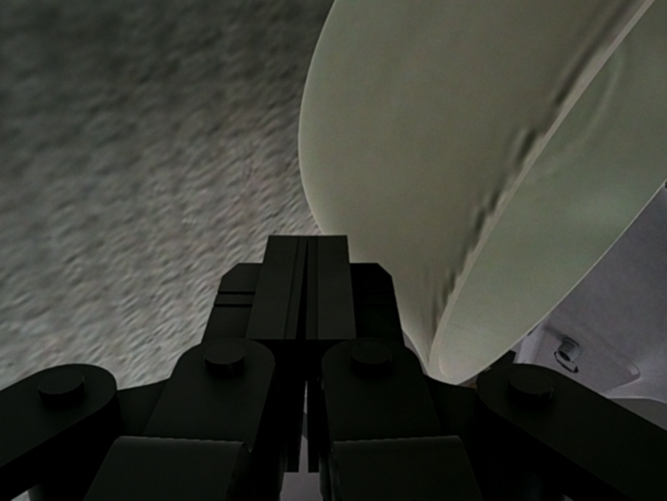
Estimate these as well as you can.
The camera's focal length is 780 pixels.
Estimate the true distance between point (494, 44) and point (223, 329).
Estimated: 2.2 in.
Estimate the true distance between point (654, 39) and point (383, 129).
Estimated: 4.2 in.
Estimate the true distance between point (495, 428) and point (290, 425).
Estimated: 1.3 in.
